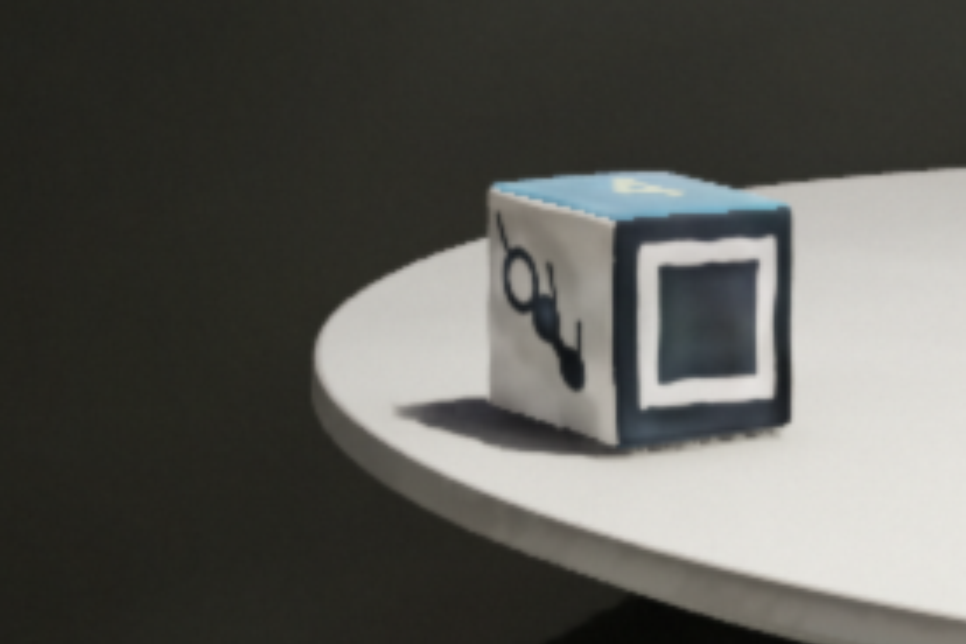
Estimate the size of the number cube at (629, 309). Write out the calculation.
Real size ~ 10.8 cm
Edge pixels: (486, 309), (791, 309)
Apparent size = 791 - 486 = 305 px
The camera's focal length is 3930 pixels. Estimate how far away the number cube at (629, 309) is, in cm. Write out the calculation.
Depth = focal length * real size / apparent size = 3930 * 10.8 / 305 = 139.2 cm
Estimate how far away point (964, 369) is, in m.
1.488
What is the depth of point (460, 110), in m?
2.030
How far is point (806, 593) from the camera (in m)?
1.168
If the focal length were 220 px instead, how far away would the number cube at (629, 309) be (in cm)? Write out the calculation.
Depth = focal length * real size / apparent size = 220 * 10.8 / 305 = 7.8 cm
